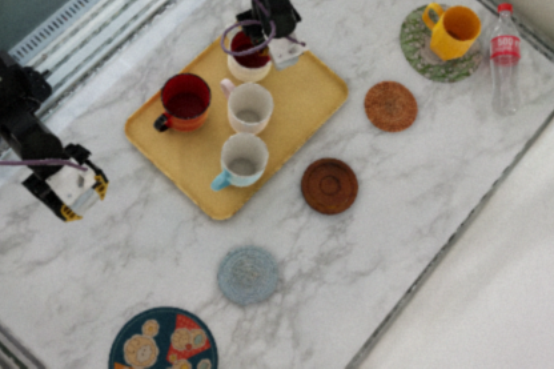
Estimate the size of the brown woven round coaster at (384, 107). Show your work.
True size ≈ 10.9 cm
Opposite edges: (371, 87), (410, 126)
Size in the image = √((410 − 371)² + (126 − 87)²) = 55 px
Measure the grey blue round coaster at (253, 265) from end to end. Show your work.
True size ≈ 10.8 cm
Opposite edges: (221, 289), (275, 261)
Size in the image = √((275 − 221)² + (289 − 261)²) = 61 px
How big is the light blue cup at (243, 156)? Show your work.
True size ≈ 9.6 cm
Opposite edges: (235, 185), (251, 134)
Size in the image = √((251 − 235)² + (185 − 134)²) = 53 px
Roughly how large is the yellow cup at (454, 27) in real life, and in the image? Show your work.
True size ≈ 9.6 cm
Opposite edges: (433, 33), (480, 21)
Size in the image = √((480 − 433)² + (33 − 21)²) = 49 px
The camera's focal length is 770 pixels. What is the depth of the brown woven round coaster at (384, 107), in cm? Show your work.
Depth = focal length × true size / size in the image = 770 × 10.9 / 55 = 152.6 cm
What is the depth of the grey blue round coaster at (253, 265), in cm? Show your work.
Depth = focal length × true size / size in the image = 770 × 10.8 / 61 = 136.3 cm
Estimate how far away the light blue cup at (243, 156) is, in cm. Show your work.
Depth = focal length × true size / size in the image = 770 × 9.6 / 53 = 139.5 cm
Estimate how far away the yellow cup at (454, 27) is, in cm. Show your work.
Depth = focal length × true size / size in the image = 770 × 9.6 / 49 = 150.9 cm
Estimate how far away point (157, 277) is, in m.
1.368
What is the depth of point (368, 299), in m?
1.415
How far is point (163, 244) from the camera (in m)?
1.389
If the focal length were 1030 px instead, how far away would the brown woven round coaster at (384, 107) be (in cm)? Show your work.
Depth = focal length × true size / size in the image = 1030 × 10.9 / 55 = 204.1 cm
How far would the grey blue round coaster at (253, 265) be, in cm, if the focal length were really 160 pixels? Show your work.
Depth = focal length × true size / size in the image = 160 × 10.8 / 61 = 28.3 cm
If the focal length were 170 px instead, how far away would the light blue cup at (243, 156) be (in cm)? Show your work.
Depth = focal length × true size / size in the image = 170 × 9.6 / 53 = 30.8 cm
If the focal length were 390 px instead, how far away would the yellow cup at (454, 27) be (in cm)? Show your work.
Depth = focal length × true size / size in the image = 390 × 9.6 / 49 = 76.4 cm
